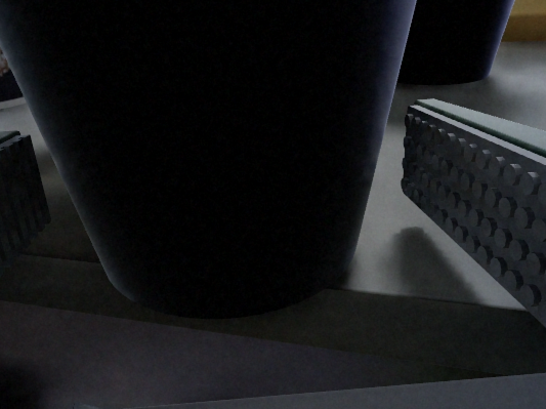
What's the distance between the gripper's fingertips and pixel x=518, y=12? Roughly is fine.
31 centimeters

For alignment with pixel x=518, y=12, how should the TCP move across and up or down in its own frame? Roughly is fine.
right 21 centimeters, then up 4 centimeters

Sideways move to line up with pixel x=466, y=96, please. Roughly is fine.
right 11 centimeters

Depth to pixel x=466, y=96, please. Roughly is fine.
21 centimeters

